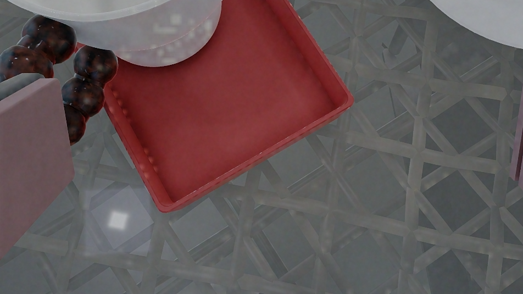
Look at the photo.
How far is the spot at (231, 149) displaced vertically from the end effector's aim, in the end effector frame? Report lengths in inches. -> 2.6 inches down
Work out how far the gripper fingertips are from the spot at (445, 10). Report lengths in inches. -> 7.4 inches
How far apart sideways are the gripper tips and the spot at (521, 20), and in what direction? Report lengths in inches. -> 4.7 inches to the right
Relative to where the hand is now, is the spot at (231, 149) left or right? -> left
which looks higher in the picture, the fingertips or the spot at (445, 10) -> the spot at (445, 10)
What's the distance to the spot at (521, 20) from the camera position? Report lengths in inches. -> 10.8 inches
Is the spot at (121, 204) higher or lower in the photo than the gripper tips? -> lower
